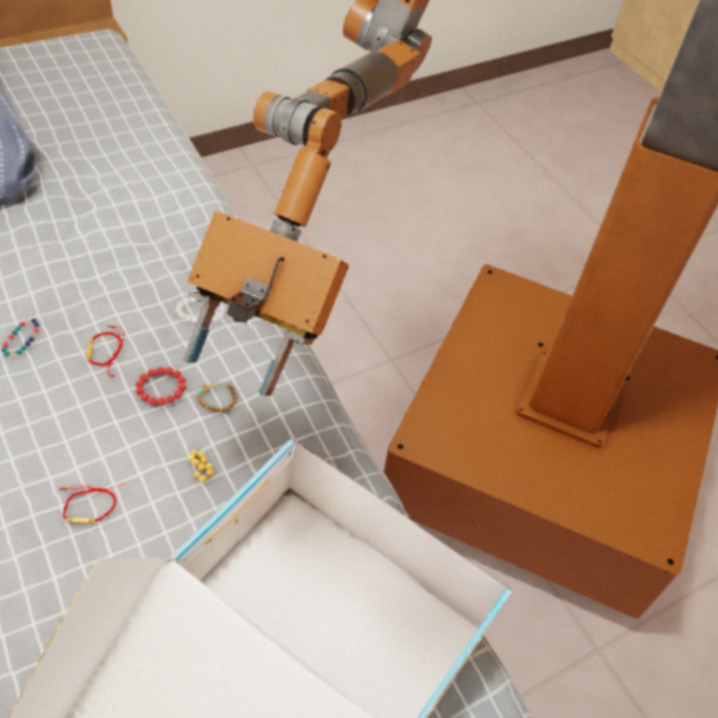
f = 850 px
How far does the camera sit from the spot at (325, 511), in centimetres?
119.6 cm

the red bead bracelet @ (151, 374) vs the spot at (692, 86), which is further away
the red bead bracelet @ (151, 374)

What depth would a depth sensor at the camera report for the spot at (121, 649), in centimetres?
99.4 cm

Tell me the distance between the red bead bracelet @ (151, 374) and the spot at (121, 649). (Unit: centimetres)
45.1 cm

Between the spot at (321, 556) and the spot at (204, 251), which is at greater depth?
the spot at (321, 556)

